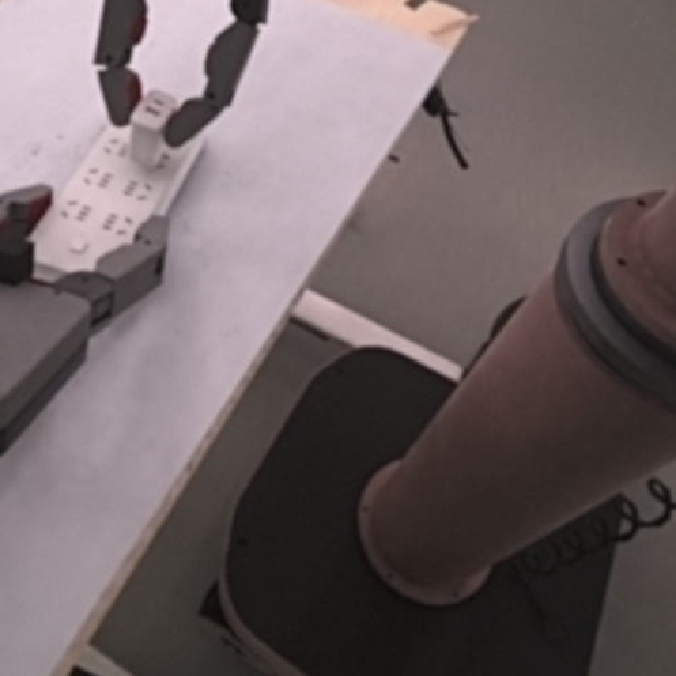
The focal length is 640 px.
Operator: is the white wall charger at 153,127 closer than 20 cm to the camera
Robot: no
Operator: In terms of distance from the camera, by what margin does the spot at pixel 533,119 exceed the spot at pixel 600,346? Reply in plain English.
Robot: Relative to the camera, the spot at pixel 533,119 is deeper than the spot at pixel 600,346 by 146 cm.
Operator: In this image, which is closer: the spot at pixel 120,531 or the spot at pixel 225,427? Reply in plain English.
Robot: Comparing the spot at pixel 120,531 and the spot at pixel 225,427, the smaller distance from the camera belongs to the spot at pixel 120,531.
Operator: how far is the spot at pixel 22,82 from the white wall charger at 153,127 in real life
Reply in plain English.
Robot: A string stretched from the white wall charger at 153,127 to the spot at pixel 22,82 would measure 24 cm.
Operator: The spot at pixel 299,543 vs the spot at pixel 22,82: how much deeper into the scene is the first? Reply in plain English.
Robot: The spot at pixel 299,543 is more remote from the camera than the spot at pixel 22,82 by 33 cm.
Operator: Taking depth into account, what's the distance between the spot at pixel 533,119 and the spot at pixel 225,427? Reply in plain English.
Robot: distance from the spot at pixel 533,119 to the spot at pixel 225,427 is roughly 130 cm
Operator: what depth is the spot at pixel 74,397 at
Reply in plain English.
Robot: From where the picture was taken, the spot at pixel 74,397 is about 48 cm away.
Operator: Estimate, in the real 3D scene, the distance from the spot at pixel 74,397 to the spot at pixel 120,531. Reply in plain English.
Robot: Measured in 3D, the distance from the spot at pixel 74,397 to the spot at pixel 120,531 is 10 cm.
